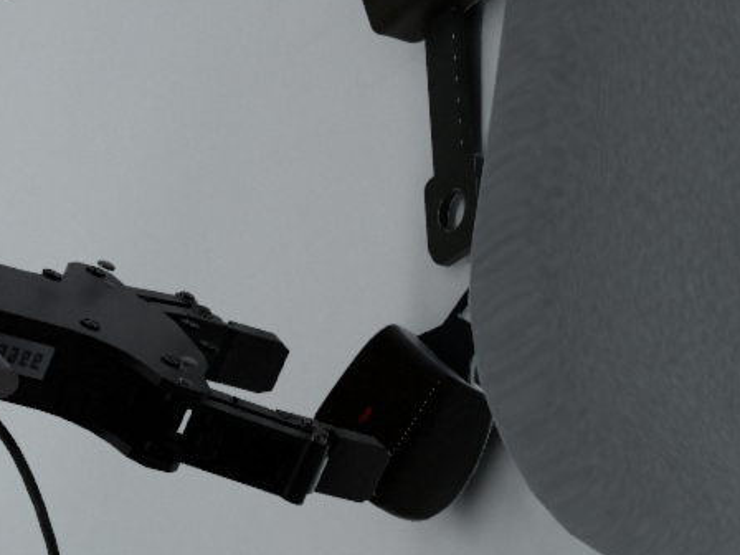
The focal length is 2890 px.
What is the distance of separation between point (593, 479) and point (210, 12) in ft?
1.95

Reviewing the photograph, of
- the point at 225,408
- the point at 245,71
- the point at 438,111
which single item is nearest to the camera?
the point at 225,408

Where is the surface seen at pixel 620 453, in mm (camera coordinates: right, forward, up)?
(45, 524, -32)

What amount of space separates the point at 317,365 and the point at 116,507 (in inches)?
5.44

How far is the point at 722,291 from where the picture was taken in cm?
59.0

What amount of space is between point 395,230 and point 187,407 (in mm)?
170

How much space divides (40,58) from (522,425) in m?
0.73

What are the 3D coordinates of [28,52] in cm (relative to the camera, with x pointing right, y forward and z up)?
(-14.5, 123.4, 9.6)

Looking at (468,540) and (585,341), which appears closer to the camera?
(585,341)

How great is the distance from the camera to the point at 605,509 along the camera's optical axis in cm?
52.8

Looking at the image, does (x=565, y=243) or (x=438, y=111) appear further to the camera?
(x=438, y=111)

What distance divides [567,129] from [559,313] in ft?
0.11

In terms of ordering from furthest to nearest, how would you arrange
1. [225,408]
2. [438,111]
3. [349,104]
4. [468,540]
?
[349,104] > [438,111] > [468,540] > [225,408]

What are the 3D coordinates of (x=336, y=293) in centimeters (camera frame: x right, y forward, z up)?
(-1.1, 96.2, -0.5)

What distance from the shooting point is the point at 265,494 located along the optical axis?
3.184ft

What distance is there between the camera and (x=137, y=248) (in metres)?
1.10

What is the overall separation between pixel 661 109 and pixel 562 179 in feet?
0.22

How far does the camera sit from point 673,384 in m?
0.57

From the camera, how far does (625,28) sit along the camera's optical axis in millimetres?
565

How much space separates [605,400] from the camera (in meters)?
0.54

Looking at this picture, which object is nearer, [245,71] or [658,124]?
[658,124]

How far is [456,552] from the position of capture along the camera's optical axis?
86.4cm

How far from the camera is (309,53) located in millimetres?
1017
